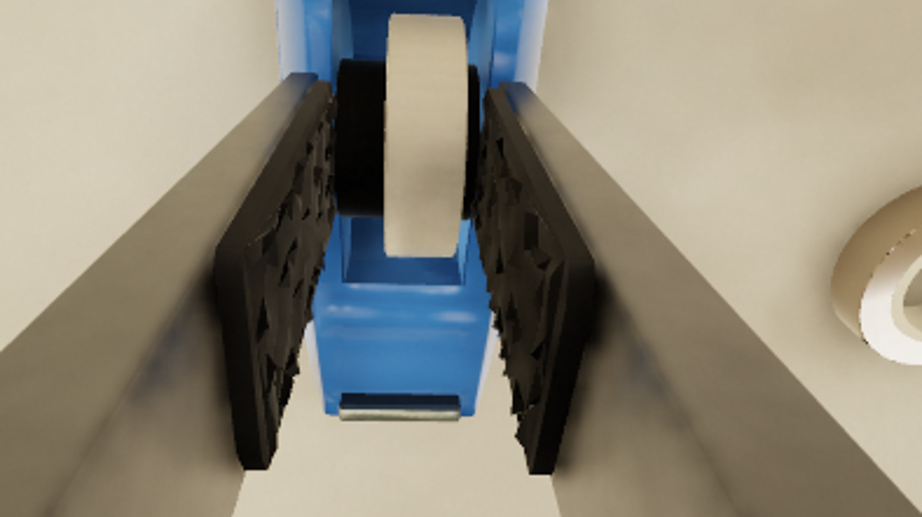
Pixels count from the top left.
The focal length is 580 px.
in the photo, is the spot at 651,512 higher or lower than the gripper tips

The spot at 651,512 is lower in the photo.

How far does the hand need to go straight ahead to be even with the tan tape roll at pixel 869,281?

Looks like 4 cm.

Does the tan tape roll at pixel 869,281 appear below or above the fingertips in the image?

In the image, the tan tape roll at pixel 869,281 is below the fingertips.

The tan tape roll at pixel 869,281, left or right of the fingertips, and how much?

Close to 12 cm right.

